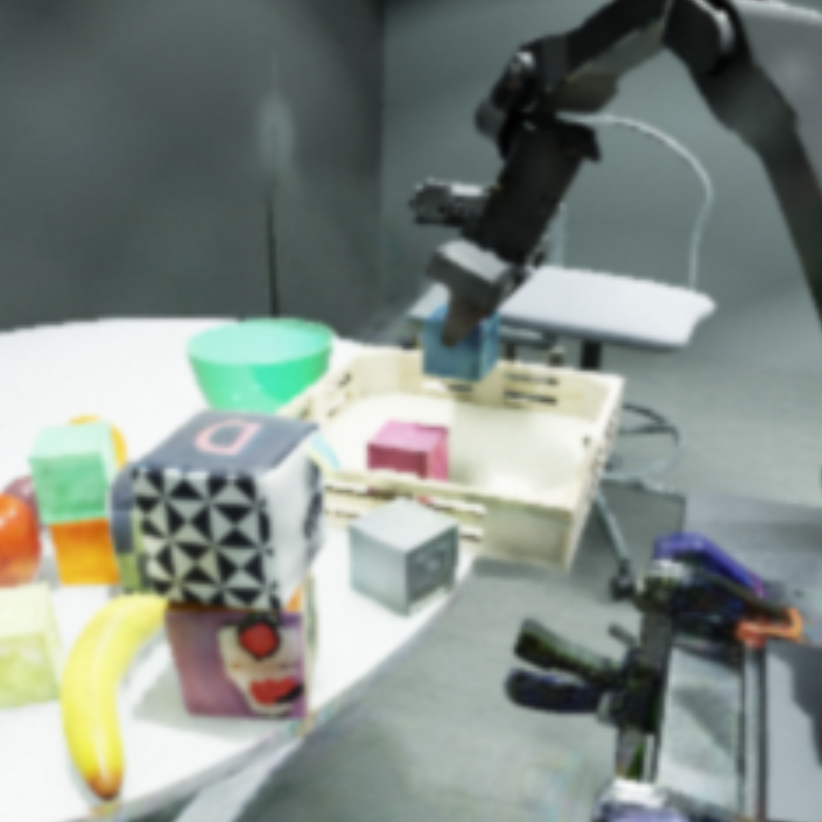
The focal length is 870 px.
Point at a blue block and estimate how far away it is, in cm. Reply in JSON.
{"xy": [456, 362], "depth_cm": 75.2}
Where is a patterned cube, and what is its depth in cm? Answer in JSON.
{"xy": [246, 470], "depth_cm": 41.2}
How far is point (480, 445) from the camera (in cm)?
82.0
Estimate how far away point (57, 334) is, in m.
1.16
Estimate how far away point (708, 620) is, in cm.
53.4
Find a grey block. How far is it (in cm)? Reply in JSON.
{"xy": [386, 568], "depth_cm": 57.5}
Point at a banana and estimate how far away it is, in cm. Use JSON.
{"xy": [82, 708], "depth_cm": 43.3}
